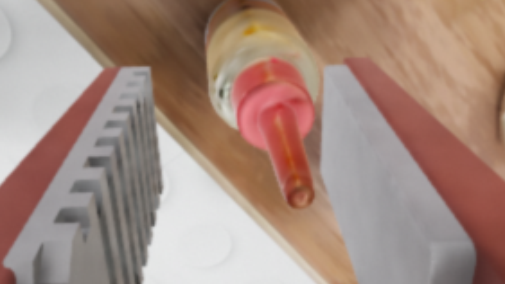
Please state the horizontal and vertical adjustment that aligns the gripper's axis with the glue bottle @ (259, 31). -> The alignment correction needed for the glue bottle @ (259, 31) in the gripper's frame is 0.009 m right and 0.010 m down.
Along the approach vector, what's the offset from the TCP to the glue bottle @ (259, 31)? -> The axial distance from the jaws to the glue bottle @ (259, 31) is 0.095 m.
